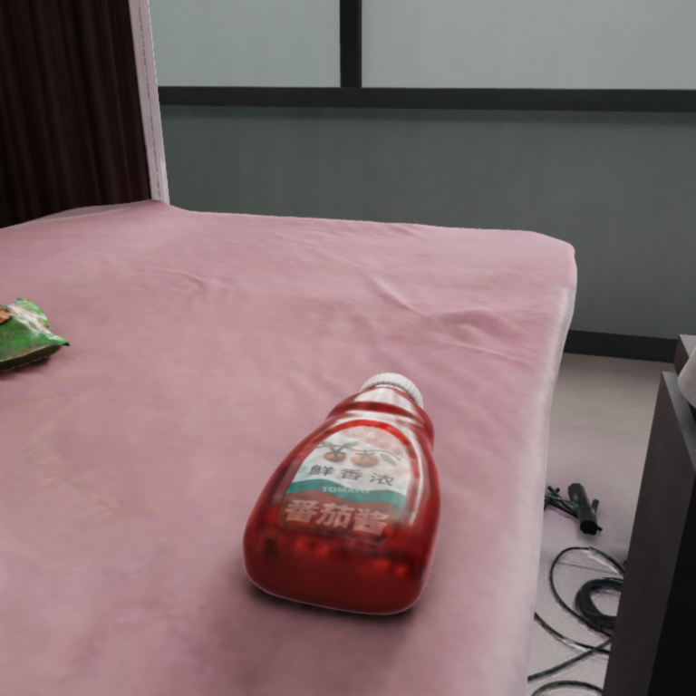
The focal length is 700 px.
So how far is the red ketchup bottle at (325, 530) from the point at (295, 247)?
58 cm
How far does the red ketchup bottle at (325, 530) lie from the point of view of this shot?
27 cm
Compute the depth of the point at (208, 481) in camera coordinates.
37 cm
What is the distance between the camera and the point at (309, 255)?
79 cm
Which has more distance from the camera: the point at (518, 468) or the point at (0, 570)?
The point at (518, 468)
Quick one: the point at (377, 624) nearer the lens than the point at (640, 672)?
Yes
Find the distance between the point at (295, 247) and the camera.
82 cm
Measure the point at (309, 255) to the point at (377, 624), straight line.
56 cm
